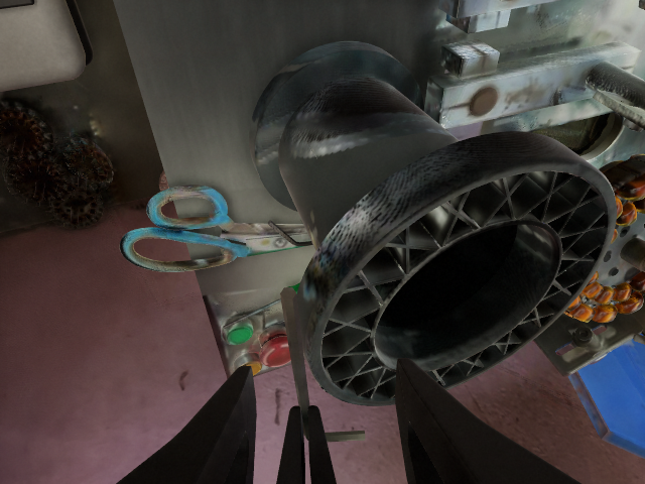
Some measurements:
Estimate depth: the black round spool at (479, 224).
approximately 19.1 cm

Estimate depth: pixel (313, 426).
approximately 14.8 cm

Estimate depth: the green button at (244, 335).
approximately 44.6 cm

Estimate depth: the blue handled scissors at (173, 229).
approximately 34.5 cm

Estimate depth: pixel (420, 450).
approximately 10.0 cm

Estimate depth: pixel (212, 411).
approximately 8.6 cm

